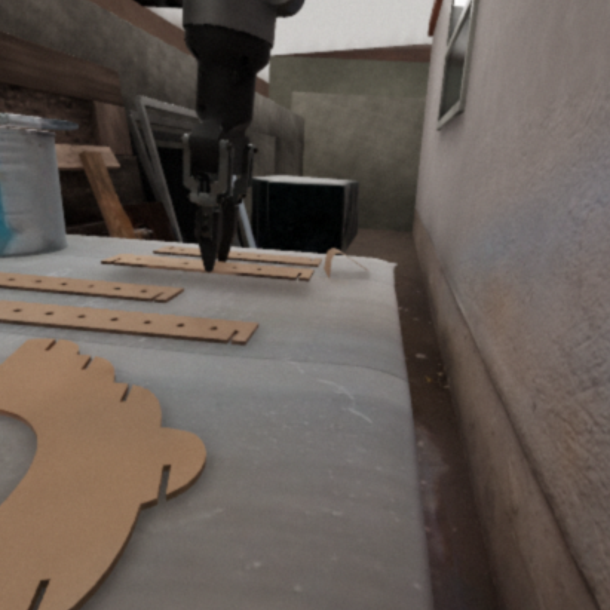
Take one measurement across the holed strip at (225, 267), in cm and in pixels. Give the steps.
Real size ~ 20.4 cm
Edges: (105, 258), (311, 275)
Size in pixels = sqrt((311 - 105)**2 + (275 - 258)**2) = 207 px
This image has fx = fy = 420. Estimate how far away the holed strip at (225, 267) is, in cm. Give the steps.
Depth = focal length * real size / size in pixels = 420 * 20.4 / 207 = 41.4 cm
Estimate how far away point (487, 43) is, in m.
1.501
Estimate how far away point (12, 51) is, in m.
1.108
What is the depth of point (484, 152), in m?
1.384
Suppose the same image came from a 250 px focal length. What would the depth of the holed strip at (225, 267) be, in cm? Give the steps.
Depth = focal length * real size / size in pixels = 250 * 20.4 / 207 = 24.6 cm
